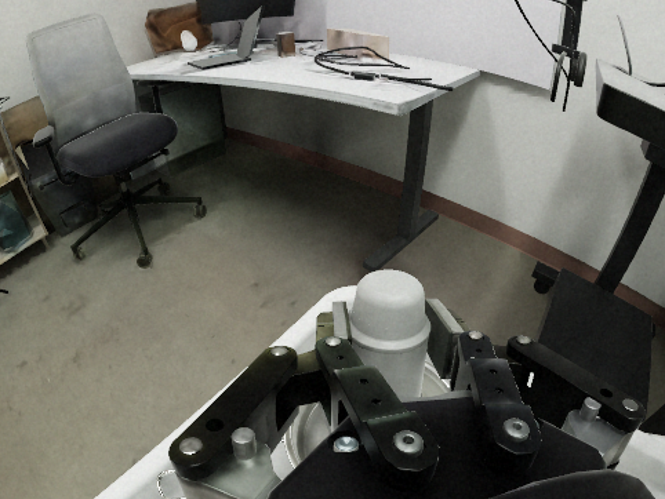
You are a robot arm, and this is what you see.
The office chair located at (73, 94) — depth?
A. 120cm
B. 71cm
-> A. 120cm
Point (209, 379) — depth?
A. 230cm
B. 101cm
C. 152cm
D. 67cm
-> B. 101cm
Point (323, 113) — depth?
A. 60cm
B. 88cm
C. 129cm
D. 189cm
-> D. 189cm
